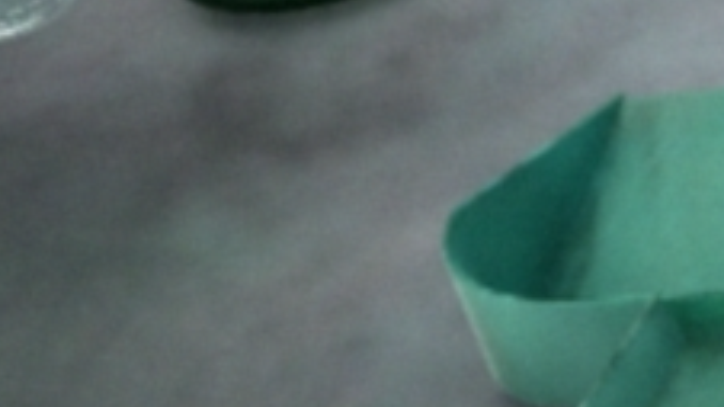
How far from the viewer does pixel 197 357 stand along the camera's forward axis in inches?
31.70

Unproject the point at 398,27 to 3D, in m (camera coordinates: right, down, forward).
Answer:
(0.008, -0.039, 0.901)

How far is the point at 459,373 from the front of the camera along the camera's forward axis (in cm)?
77.0

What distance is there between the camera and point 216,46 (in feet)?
3.022

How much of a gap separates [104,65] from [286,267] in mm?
122

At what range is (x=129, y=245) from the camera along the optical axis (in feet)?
2.799

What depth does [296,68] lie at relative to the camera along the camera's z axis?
0.899 m

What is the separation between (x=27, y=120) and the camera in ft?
3.012

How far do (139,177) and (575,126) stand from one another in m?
0.112

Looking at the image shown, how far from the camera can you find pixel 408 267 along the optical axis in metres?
0.810

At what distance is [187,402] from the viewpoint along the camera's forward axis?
0.792 metres

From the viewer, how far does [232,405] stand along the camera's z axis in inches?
30.92

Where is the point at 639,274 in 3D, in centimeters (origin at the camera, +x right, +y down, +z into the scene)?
(5.3, 1.3, 77.6)

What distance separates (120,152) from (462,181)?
0.307ft

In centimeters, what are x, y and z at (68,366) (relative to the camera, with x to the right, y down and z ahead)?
(-5.8, 3.3, 81.7)
